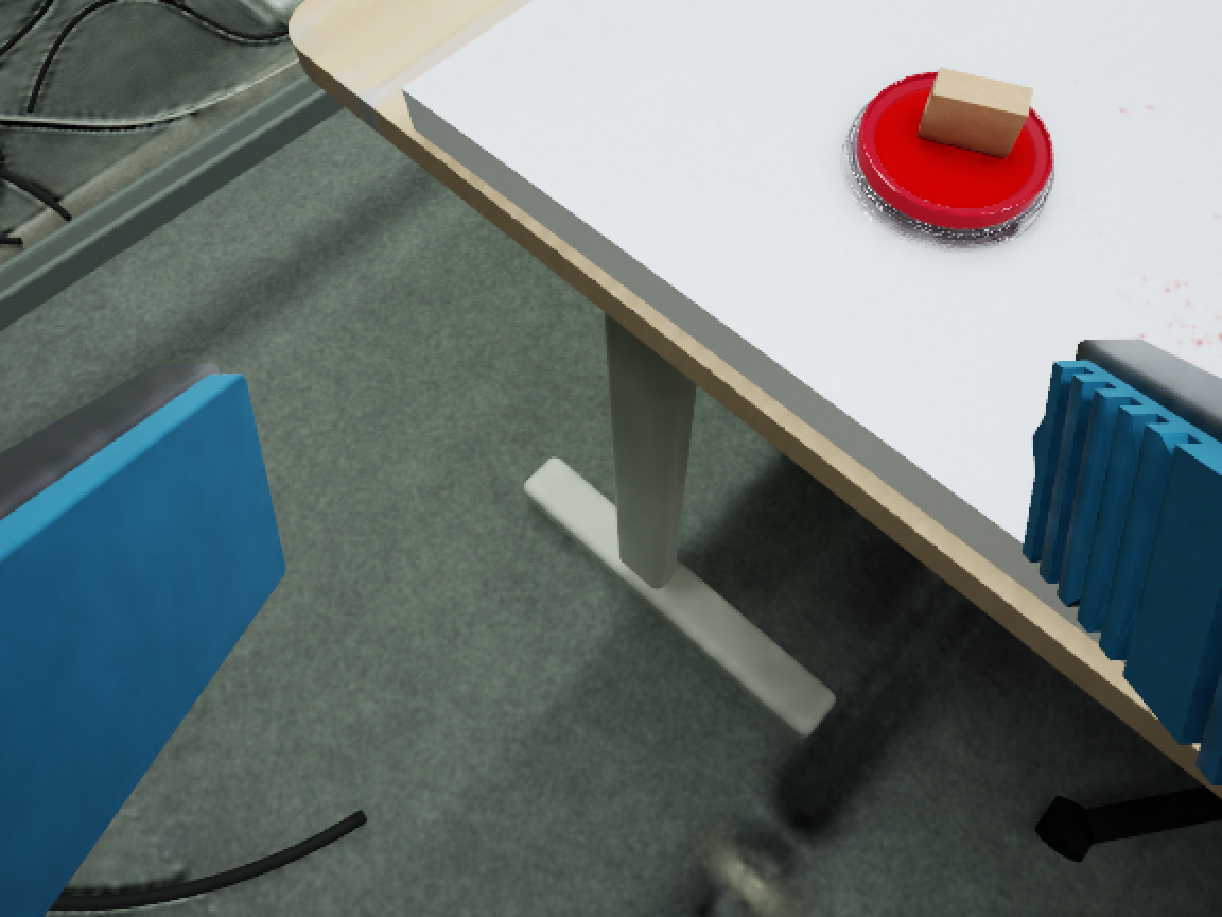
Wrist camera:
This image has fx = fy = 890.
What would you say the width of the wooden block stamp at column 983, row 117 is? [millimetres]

roughly 36 millimetres

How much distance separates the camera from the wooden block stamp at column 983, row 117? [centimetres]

roughly 32.8 centimetres

